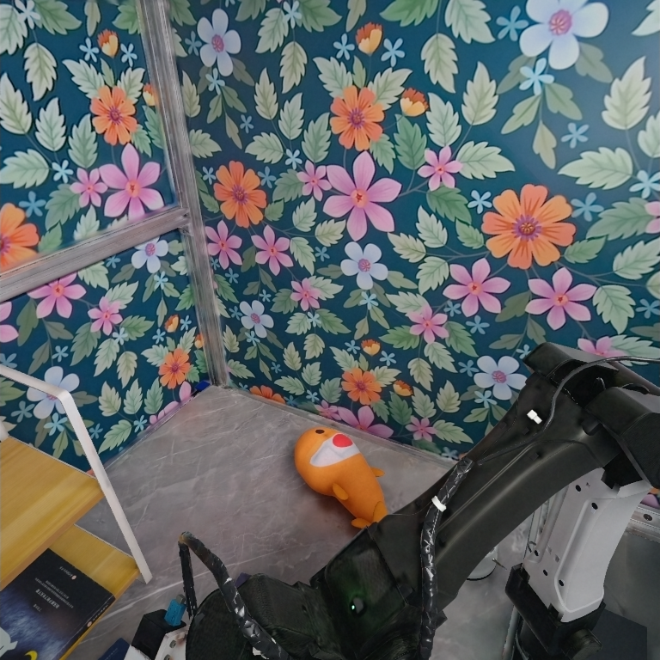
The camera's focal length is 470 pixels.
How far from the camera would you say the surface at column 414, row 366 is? 0.885 m.
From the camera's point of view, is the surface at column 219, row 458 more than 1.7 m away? No.
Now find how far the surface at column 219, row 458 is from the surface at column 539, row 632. 0.591 m.
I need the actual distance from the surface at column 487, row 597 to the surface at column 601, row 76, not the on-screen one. 0.678 m.
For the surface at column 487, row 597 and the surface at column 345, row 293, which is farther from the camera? The surface at column 345, row 293.
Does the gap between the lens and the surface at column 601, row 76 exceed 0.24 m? Yes.
